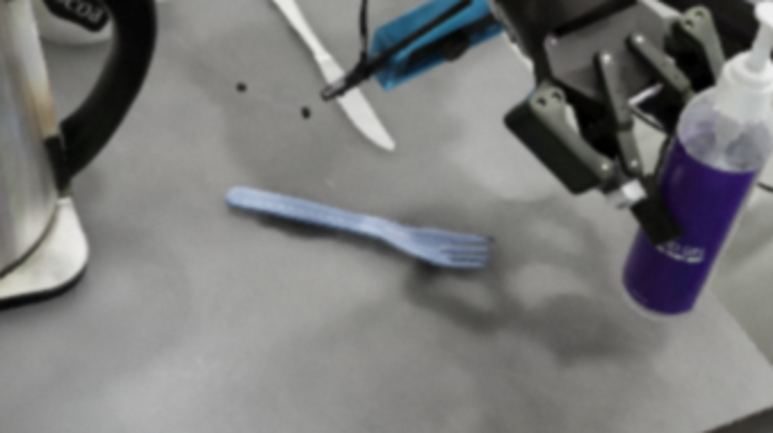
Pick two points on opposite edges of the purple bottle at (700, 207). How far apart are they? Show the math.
Physical size ~ 4.5 cm
Opposite edges: (659, 188), (737, 225)
Apparent size = sqrt((737 - 659)**2 + (225 - 188)**2) = 86 px
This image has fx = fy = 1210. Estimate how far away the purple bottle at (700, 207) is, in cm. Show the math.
Distance from the camera = focal length * physical size / apparent size = 1210 * 4.5 / 86 = 63.3 cm
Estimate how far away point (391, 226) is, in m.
0.770
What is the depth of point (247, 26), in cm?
91.6
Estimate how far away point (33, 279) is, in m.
0.719
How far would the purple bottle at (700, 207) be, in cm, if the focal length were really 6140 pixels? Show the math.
Distance from the camera = focal length * physical size / apparent size = 6140 * 4.5 / 86 = 321.3 cm
